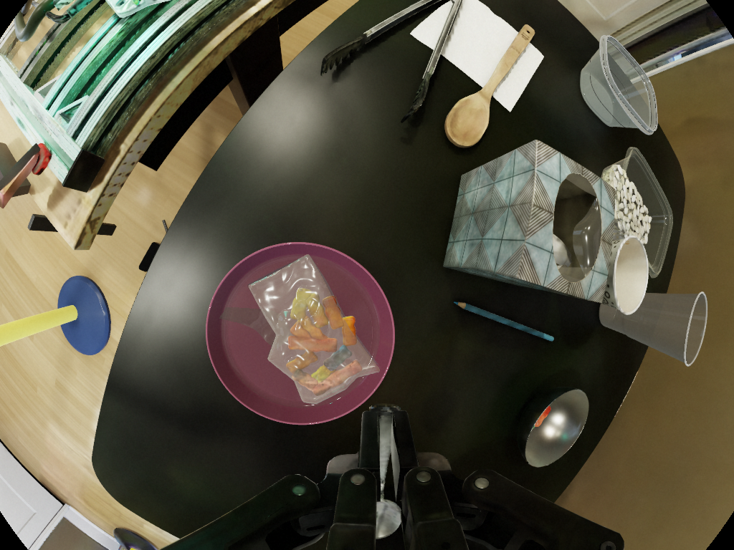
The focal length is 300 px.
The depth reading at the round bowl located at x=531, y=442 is 13.7 inches.
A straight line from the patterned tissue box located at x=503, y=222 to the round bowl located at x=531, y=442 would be 13.5 inches long.
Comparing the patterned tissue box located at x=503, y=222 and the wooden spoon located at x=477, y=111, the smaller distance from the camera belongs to the patterned tissue box.
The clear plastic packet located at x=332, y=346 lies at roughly 11.0 inches from the camera.
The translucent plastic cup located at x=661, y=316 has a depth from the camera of 9.9 inches.
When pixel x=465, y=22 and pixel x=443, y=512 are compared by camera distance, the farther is pixel x=465, y=22.
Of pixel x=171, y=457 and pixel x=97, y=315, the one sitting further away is pixel x=97, y=315.
